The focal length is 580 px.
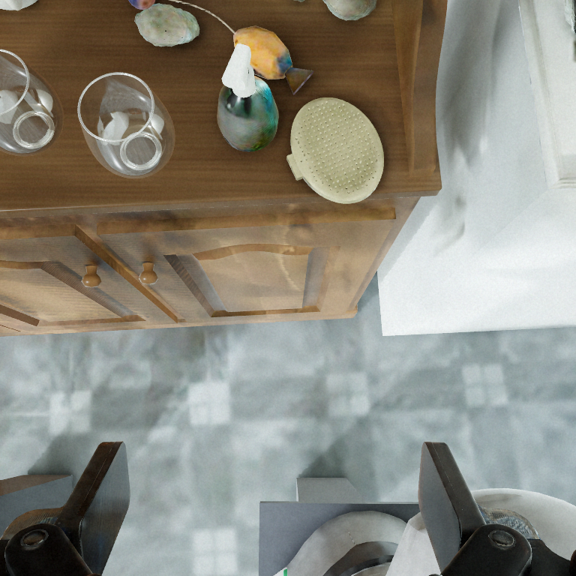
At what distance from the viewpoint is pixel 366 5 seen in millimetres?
624

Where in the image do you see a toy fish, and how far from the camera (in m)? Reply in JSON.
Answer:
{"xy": [265, 58], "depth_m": 0.598}

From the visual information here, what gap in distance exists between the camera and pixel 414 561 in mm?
205

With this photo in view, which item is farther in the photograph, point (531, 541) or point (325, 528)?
point (325, 528)

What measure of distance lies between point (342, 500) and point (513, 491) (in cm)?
78.1

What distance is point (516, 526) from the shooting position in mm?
134

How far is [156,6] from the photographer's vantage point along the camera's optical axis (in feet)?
1.96

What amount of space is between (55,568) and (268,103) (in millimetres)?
504

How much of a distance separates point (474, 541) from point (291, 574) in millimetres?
418

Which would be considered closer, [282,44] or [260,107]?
[260,107]

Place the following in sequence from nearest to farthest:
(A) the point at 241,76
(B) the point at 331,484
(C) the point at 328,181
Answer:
1. (A) the point at 241,76
2. (C) the point at 328,181
3. (B) the point at 331,484

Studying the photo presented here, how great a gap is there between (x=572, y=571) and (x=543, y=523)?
0.276ft

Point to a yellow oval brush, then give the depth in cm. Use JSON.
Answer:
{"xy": [343, 142], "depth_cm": 60.0}

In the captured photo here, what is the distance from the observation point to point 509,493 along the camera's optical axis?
0.22m

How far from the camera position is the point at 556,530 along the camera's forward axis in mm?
191

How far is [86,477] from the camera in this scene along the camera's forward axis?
14.7 centimetres

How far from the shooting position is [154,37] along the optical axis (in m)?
0.60

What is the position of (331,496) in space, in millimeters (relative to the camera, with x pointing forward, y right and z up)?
(993, 74, -358)

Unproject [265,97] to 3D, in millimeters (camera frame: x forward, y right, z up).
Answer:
(555, -22, 182)

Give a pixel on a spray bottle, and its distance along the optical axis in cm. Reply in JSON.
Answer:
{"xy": [258, 126], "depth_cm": 56.9}

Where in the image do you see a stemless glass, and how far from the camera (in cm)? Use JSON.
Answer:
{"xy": [145, 134], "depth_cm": 52.3}
